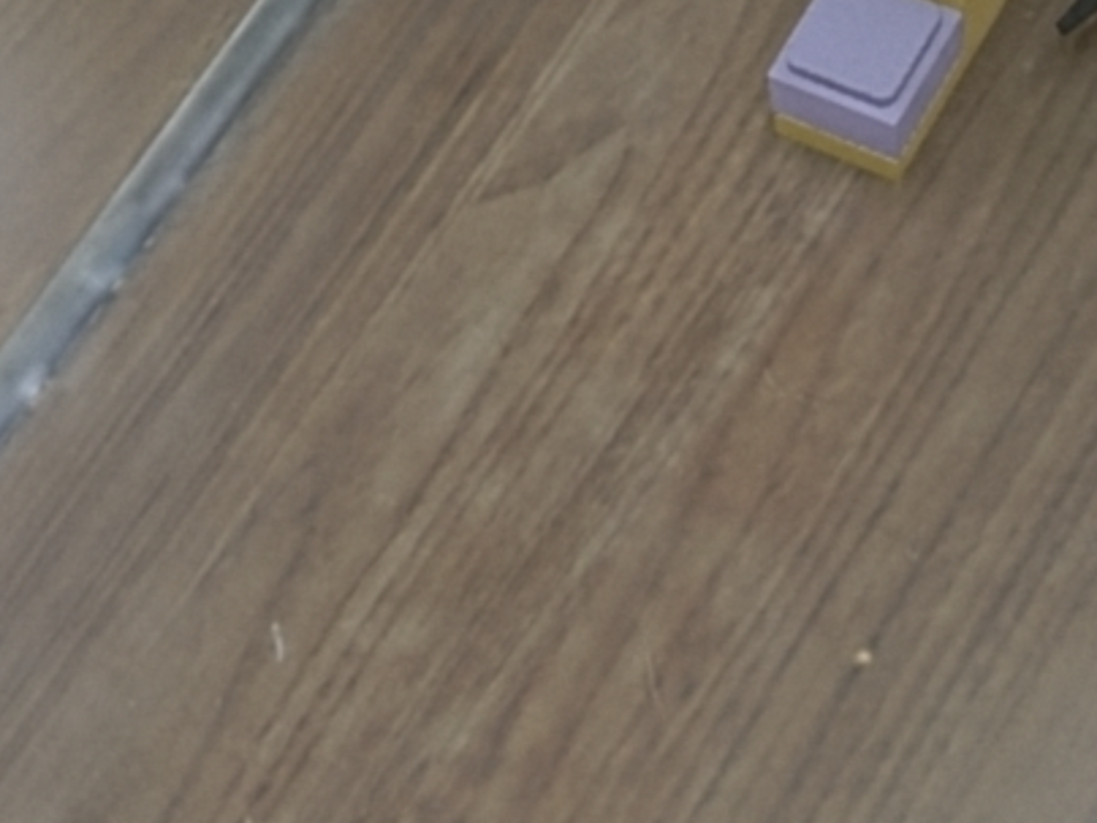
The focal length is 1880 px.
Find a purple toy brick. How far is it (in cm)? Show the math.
Location: (834, 74)
Endpoints: (793, 31), (939, 91)
Size in the image = √((939 − 793)² + (91 − 31)²) = 158 px
Real size ≈ 3.7 cm
Depth = focal length × real size ÷ size in the image = 1880 × 3.7 ÷ 158 = 44.0 cm
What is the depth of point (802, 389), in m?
0.432
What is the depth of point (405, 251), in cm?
47.8
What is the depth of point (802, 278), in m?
0.442
